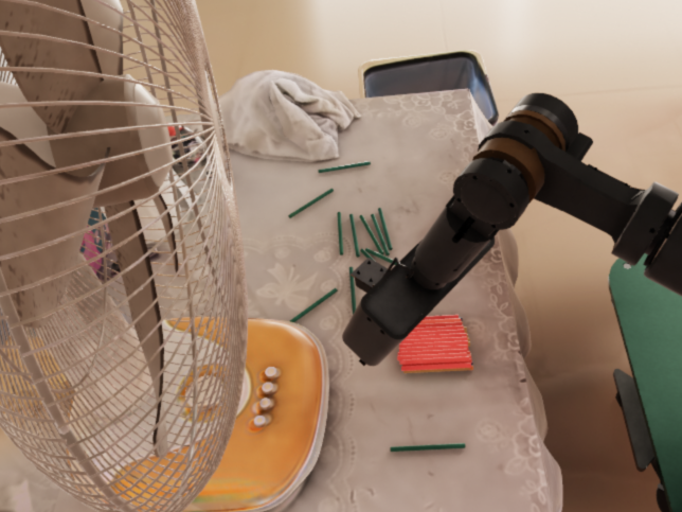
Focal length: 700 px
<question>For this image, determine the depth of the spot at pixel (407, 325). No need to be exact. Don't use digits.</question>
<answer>Fifty-seven centimetres</answer>
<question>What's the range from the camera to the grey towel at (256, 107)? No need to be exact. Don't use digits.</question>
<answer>One hundred six centimetres</answer>
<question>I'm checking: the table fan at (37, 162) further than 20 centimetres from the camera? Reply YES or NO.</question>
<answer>YES</answer>
